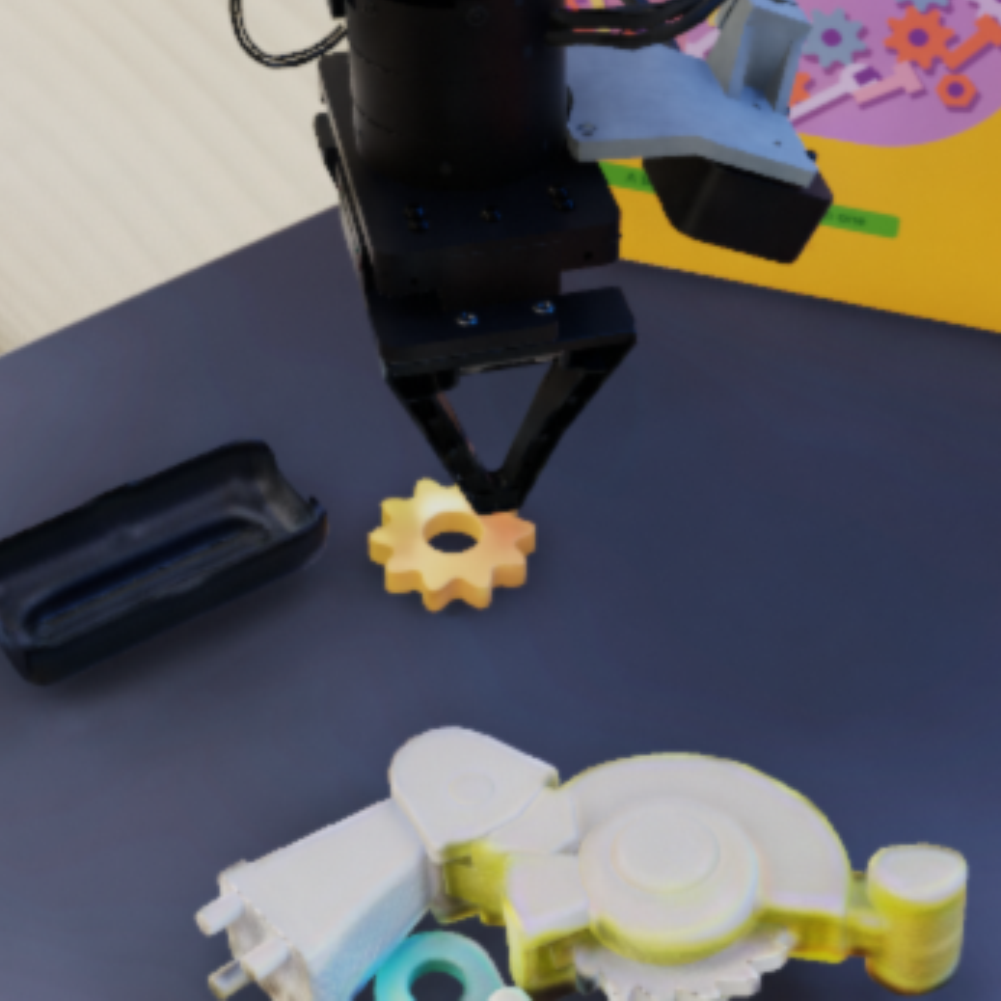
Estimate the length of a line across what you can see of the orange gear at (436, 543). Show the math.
Real span ≈ 5.3 cm
Opposite edges: (382, 520), (523, 581)
Span in the image = √((523 - 382)² + (581 - 520)²) = 154 px
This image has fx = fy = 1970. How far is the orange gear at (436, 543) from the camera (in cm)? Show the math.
Distance from the camera = focal length × real span / span in the image = 1970 × 5.3 / 154 = 67.8 cm
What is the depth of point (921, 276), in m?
0.748
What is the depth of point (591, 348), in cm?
52.7
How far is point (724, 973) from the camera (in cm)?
50.3
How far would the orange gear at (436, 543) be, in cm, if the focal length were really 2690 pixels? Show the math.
Distance from the camera = focal length × real span / span in the image = 2690 × 5.3 / 154 = 92.6 cm
